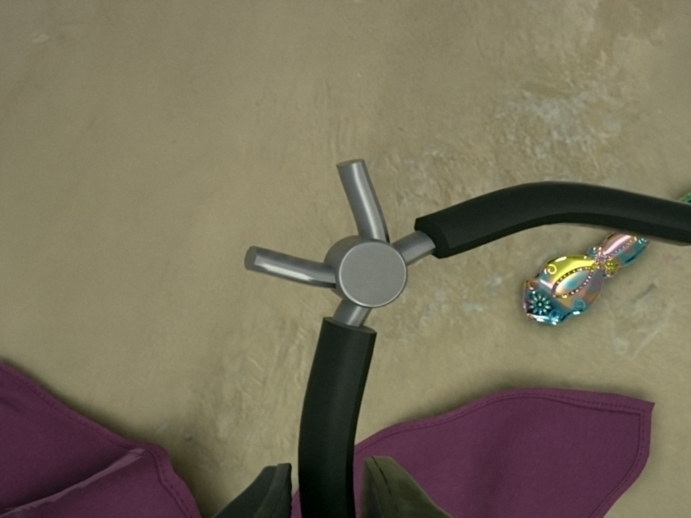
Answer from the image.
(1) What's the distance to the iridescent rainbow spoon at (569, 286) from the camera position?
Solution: ~258 millimetres.
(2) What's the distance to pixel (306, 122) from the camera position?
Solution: ~288 millimetres.
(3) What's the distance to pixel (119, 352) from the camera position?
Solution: ~277 millimetres.
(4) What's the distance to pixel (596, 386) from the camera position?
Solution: ~254 millimetres.
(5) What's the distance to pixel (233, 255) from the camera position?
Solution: ~280 millimetres.
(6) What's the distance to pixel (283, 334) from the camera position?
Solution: ~271 millimetres.
